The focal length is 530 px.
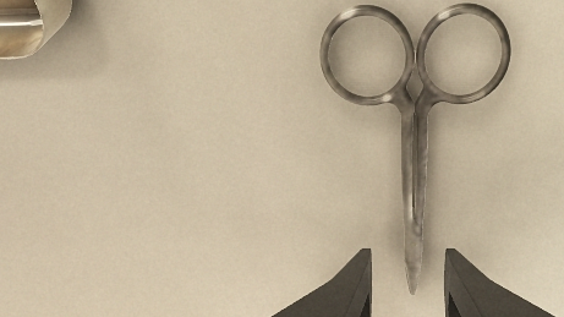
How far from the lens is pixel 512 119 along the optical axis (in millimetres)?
133

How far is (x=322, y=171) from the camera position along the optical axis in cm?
15.5

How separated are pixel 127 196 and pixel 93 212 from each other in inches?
0.57

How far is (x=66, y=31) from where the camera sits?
0.14 metres

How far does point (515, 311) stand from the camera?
97 mm

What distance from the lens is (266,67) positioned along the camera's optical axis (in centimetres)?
13.8

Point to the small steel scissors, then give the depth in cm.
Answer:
(395, 94), 13.2 cm

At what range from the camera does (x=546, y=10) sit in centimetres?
11.5

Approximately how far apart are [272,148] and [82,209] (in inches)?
2.61

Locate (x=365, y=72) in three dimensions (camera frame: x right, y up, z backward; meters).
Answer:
(0.021, 0.021, -0.133)

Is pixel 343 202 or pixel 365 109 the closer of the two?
pixel 365 109

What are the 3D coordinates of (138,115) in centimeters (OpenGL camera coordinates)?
(-3.5, 1.0, -15.3)

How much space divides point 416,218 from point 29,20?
4.25 inches

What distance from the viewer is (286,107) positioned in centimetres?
14.3

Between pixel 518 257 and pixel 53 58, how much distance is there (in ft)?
0.47

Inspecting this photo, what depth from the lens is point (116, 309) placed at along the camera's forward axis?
0.21 m
